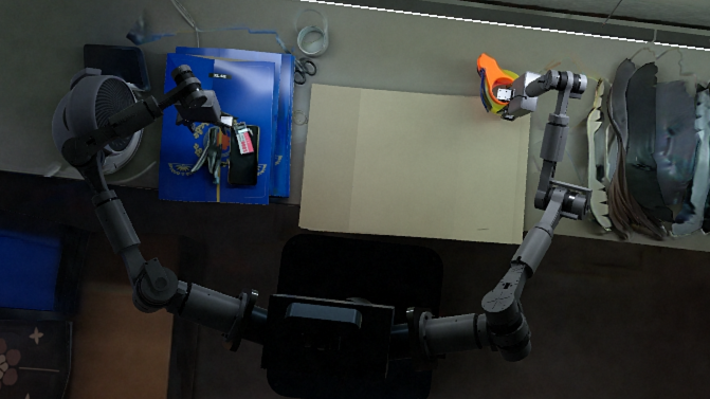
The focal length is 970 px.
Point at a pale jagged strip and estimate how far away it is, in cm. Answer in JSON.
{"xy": [592, 181], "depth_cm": 265.7}
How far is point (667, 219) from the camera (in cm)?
266.2
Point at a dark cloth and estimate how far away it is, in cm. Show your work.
Position in the image: (678, 171)
Opposite edges: (671, 205), (679, 80)
Span in pixels = √((679 - 671)² + (205 - 80)²) = 125 px
True span ≈ 35.3 cm
Depth = focal length × true span / span in pixels = 970 × 35.3 / 125 = 273.9 cm
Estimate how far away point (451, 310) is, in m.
3.398
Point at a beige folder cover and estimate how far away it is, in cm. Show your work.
Position in the image: (428, 138)
Opposite edges: (305, 155), (516, 173)
Span in pixels = √((516 - 305)² + (173 - 155)²) = 212 px
True span ≈ 58.1 cm
Depth = focal length × true span / span in pixels = 970 × 58.1 / 212 = 265.8 cm
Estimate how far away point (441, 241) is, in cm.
341.6
